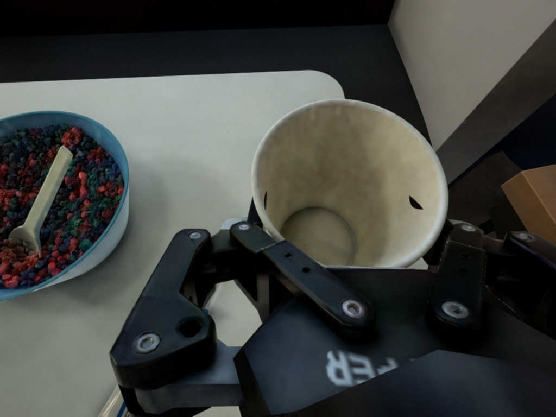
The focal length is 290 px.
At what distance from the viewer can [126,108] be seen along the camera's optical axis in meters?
0.365

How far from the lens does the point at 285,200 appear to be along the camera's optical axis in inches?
8.12

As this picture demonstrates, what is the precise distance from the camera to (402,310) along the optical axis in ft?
0.264

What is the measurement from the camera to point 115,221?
0.232 m

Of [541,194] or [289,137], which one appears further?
[541,194]

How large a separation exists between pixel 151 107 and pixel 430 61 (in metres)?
0.618

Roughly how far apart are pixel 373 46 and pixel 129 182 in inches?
29.80

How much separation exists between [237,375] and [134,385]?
0.075ft

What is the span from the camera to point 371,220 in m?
0.198

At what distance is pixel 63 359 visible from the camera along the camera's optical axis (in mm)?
247

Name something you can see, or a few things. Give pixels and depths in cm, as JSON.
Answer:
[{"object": "white spoon", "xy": [59, 162], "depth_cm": 19.8}]

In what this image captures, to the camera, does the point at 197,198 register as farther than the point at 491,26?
No

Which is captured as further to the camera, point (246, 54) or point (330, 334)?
point (246, 54)

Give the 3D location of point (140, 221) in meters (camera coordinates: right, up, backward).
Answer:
(-0.144, -0.014, -0.302)

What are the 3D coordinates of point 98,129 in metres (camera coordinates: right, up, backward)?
(-0.171, 0.075, -0.273)

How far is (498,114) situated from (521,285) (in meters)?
0.597

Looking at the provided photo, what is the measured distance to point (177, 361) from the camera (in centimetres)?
6.6

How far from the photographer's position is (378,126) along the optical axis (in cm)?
15.1
